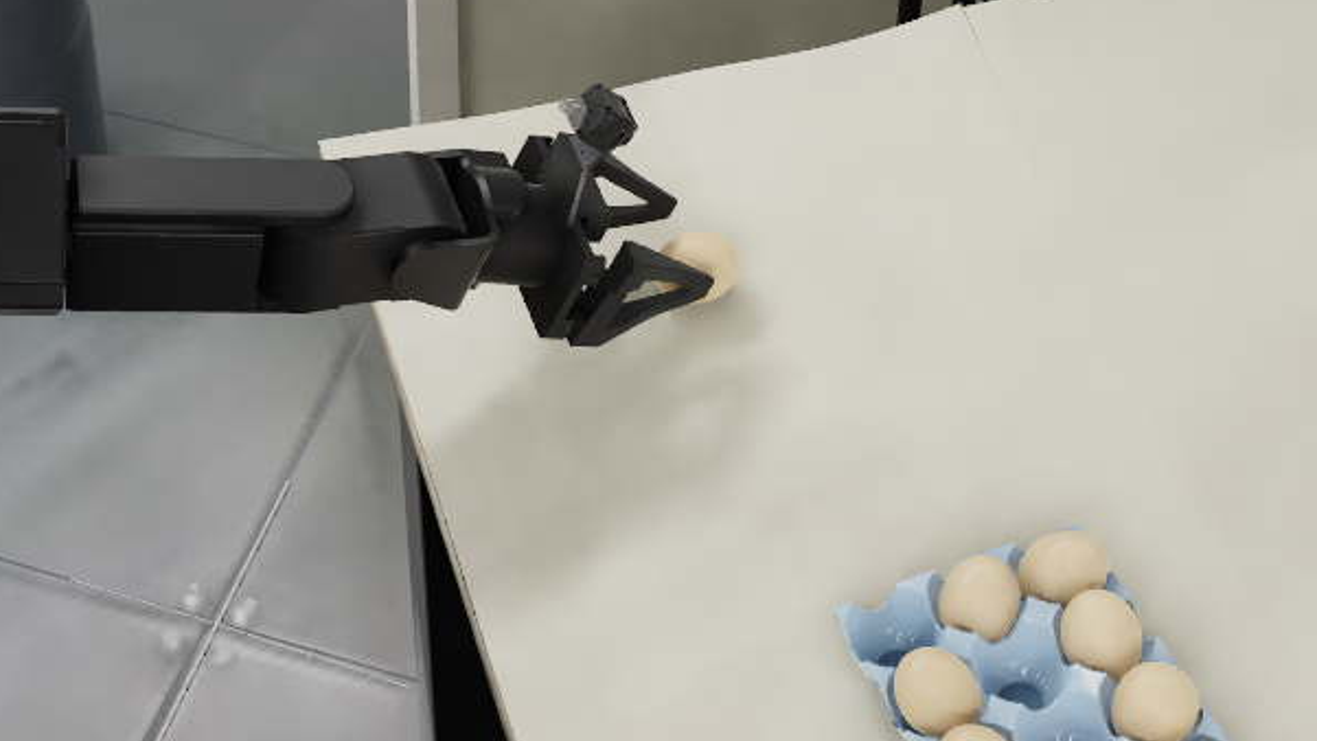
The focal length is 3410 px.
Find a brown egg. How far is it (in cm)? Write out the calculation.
Location: (985, 586)
Edges: (943, 585), (1018, 606)
Span in pixels = √((1018 − 943)² + (606 − 585)²) = 78 px
Actual span ≈ 4.0 cm
Distance = focal length × actual span ÷ span in pixels = 3410 × 4.0 ÷ 78 = 174.9 cm
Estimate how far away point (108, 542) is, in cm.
280.5
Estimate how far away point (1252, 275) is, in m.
1.97
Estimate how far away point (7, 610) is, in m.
2.76
